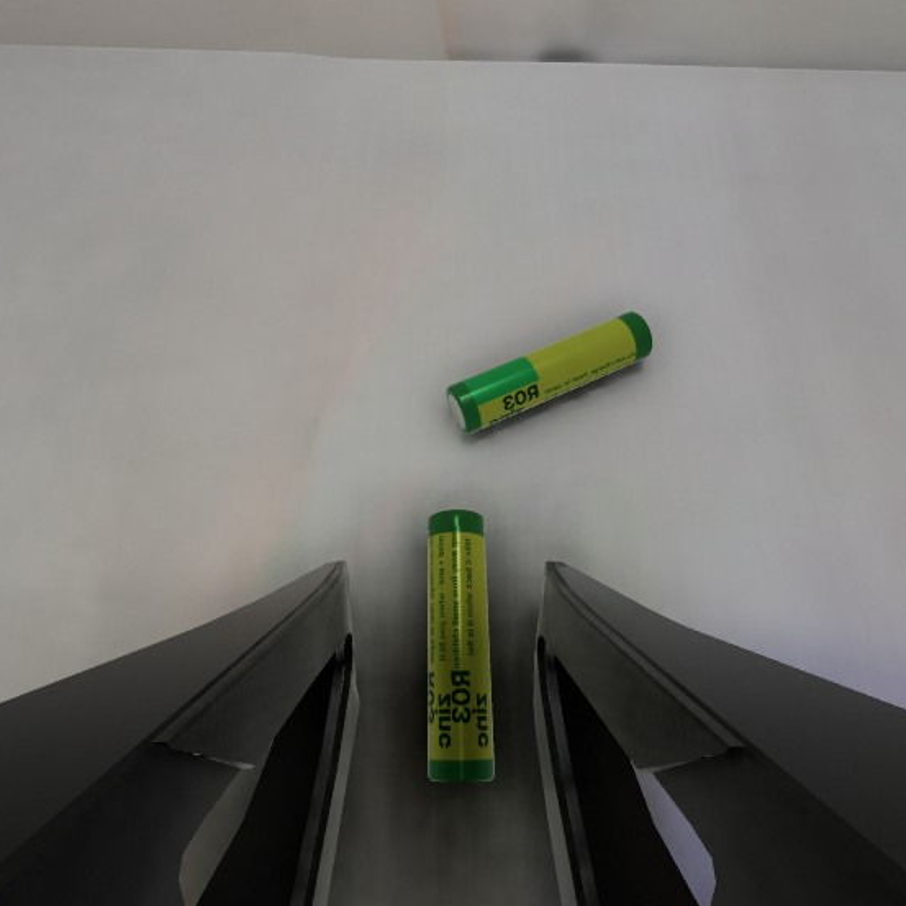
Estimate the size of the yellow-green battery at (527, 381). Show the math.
Physical size ~ 4.3 cm
Edge pixels: (452, 413), (650, 330)
Size in the image = sqrt((650 - 452)**2 + (413 - 330)**2) = 215 px
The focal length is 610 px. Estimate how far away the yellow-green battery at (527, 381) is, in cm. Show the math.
Distance = focal length * physical size / size in the image = 610 * 4.3 / 215 = 12.2 cm
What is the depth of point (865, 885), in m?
0.027
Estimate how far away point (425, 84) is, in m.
0.166
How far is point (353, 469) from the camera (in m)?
0.121
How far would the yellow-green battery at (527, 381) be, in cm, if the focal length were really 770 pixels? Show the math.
Distance = focal length * physical size / size in the image = 770 * 4.3 / 215 = 15.4 cm
